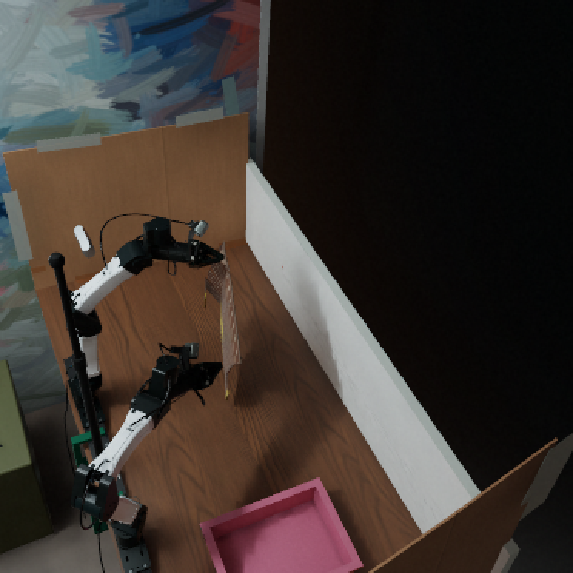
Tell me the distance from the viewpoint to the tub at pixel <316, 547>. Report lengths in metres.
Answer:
~2.19 meters
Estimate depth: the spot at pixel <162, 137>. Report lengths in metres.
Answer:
~2.59 meters
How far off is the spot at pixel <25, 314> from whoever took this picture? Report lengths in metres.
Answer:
~2.93 meters
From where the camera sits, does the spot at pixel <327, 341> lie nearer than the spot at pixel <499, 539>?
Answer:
no
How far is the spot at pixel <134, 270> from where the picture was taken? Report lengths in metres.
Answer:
~2.11 meters
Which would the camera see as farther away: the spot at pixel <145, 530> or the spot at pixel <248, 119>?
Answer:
the spot at pixel <248, 119>
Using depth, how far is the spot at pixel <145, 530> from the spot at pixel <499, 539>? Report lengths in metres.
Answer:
~1.00 meters
